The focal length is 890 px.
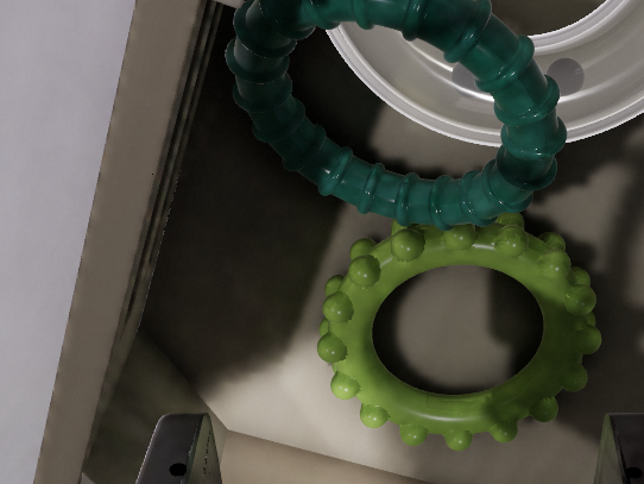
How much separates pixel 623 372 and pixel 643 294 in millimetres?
25

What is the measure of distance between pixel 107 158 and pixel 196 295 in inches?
3.08

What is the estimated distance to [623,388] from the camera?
0.226 m

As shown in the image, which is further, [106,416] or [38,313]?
[38,313]

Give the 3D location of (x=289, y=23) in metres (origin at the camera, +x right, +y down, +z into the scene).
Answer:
(-0.005, -0.037, 0.153)

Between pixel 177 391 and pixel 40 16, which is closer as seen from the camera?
pixel 40 16

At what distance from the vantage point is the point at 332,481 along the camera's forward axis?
0.237 meters

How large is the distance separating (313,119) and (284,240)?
0.103ft

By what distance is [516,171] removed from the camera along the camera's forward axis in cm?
16.2

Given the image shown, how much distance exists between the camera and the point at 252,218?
0.207 metres

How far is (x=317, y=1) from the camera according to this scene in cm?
14.7

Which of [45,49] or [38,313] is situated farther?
[38,313]

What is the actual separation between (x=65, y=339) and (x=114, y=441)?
1.58 inches

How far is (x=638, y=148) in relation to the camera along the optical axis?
19.1 centimetres

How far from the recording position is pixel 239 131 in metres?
0.196

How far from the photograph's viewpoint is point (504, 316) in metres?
0.216

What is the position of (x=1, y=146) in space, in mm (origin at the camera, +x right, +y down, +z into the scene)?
(-70, -21, 205)
